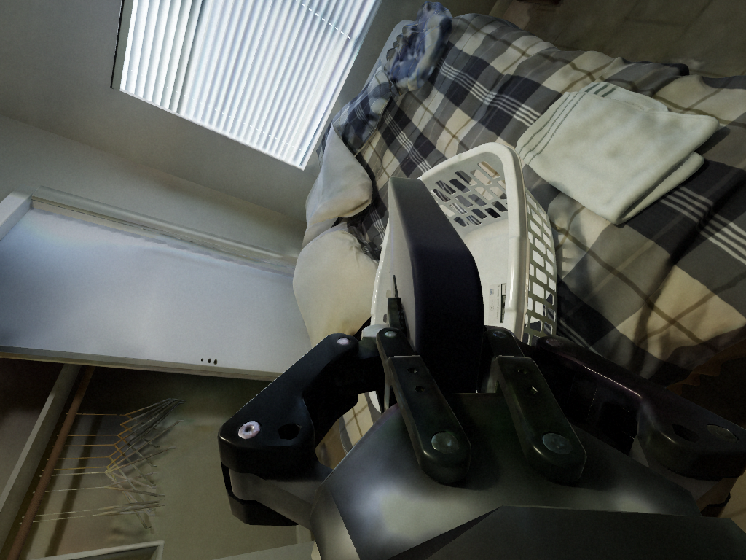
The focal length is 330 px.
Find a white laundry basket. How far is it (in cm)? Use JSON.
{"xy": [524, 264], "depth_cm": 54.9}
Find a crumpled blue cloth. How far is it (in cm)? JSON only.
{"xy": [423, 53], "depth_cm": 138.1}
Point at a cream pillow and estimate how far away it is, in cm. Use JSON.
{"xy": [350, 192], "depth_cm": 147.7}
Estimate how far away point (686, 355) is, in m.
0.68
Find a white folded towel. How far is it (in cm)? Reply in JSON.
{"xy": [588, 155], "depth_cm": 72.2}
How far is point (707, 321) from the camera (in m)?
0.61
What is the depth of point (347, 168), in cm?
153.0
